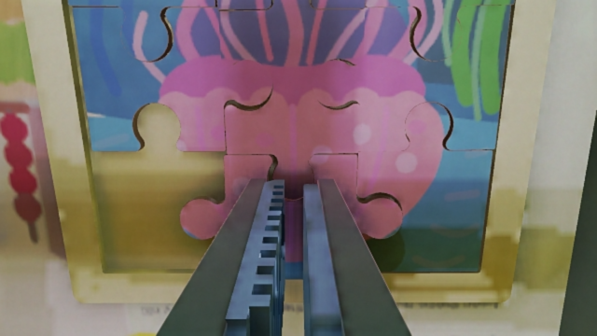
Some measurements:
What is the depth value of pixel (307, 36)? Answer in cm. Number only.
7.8

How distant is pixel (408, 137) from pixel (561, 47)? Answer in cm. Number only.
3.8

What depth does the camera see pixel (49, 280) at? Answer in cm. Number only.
9.8

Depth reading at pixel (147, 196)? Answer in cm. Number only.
9.0

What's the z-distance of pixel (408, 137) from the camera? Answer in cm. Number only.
8.4

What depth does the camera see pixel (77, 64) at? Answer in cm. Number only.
8.3

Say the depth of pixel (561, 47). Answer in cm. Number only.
8.2

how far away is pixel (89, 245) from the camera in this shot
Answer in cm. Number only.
9.1

